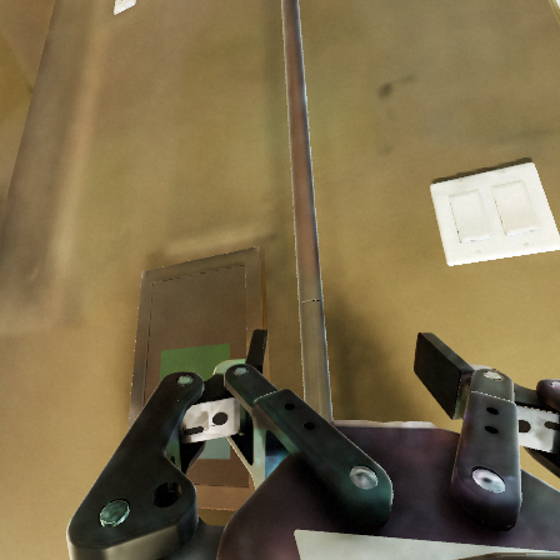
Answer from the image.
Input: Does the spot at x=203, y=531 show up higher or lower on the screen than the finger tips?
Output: lower
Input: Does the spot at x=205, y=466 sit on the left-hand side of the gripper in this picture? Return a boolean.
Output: true
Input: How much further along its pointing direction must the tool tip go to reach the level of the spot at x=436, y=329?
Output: 20.0 centimeters
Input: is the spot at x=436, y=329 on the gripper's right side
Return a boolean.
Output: true
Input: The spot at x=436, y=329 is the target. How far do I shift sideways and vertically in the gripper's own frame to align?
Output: 15.2 centimeters to the right and 8.0 centimeters down
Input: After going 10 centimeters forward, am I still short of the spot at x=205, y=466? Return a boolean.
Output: true
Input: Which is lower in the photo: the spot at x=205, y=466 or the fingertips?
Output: the spot at x=205, y=466
